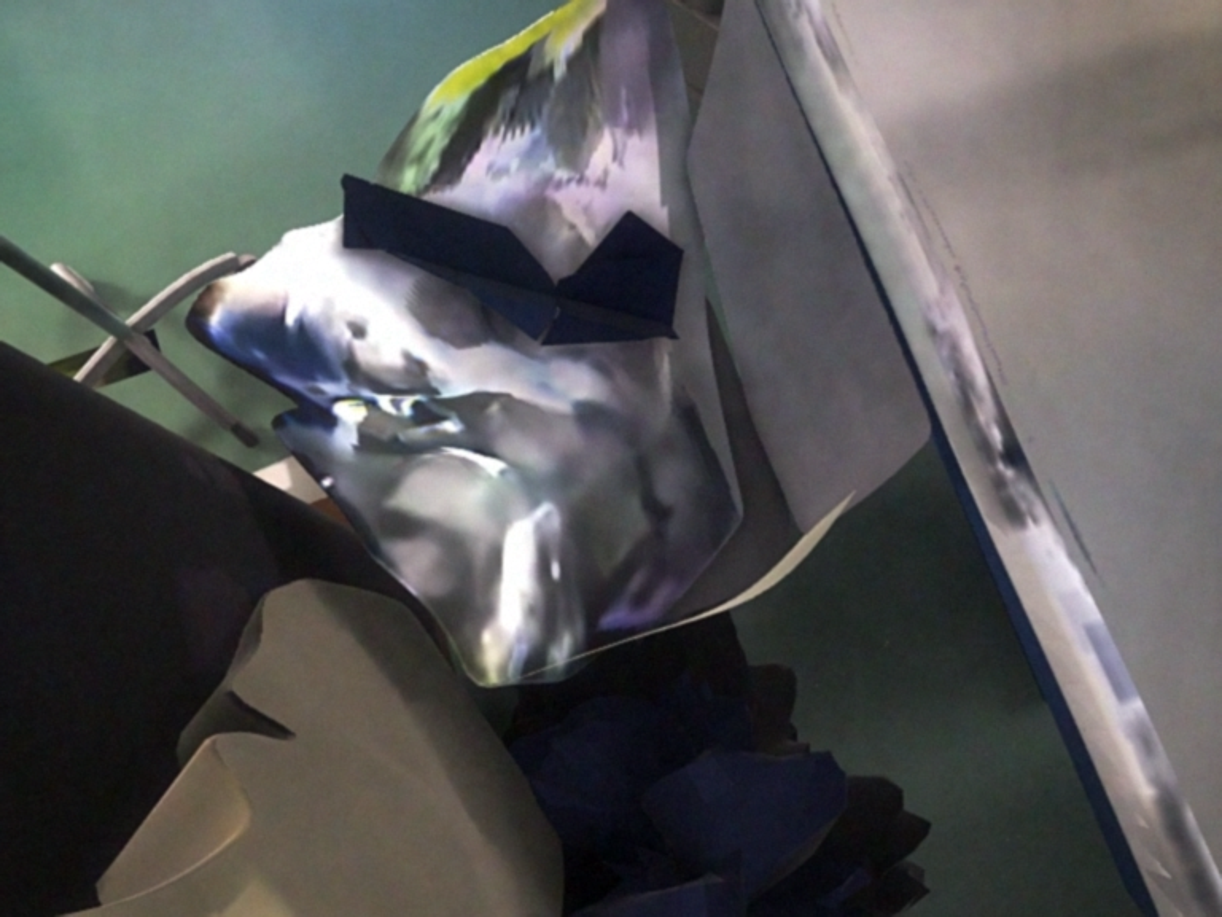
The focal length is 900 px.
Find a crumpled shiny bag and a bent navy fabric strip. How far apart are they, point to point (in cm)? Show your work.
Crumpled shiny bag: pixel (677, 511), depth ≈ 66.0 cm
Bent navy fabric strip: pixel (455, 245), depth ≈ 64.2 cm
Gap across the image ≈ 24.8 cm
Depth gap = 66.0 - 64.2 = 1.8 cm
Total distance = sqrt(gap across the image^2 + depth gap^2) = sqrt(24.8^2 + 1.8^2) = 24.9 cm
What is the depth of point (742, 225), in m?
0.62
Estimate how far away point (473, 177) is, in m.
0.65
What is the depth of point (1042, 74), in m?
0.46
